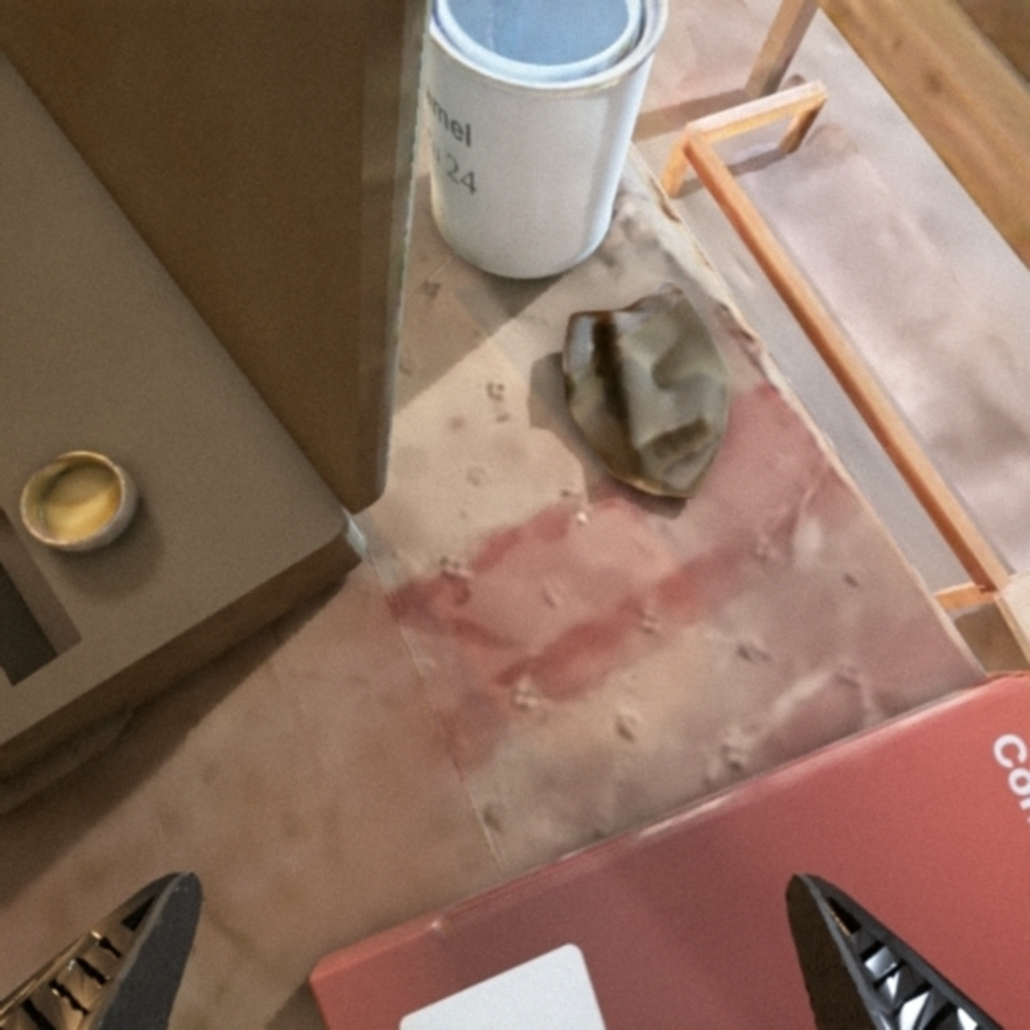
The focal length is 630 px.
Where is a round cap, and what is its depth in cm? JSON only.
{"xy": [65, 501], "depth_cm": 25.0}
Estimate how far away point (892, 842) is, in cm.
27.5
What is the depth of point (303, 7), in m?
0.113
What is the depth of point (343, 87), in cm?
11.6
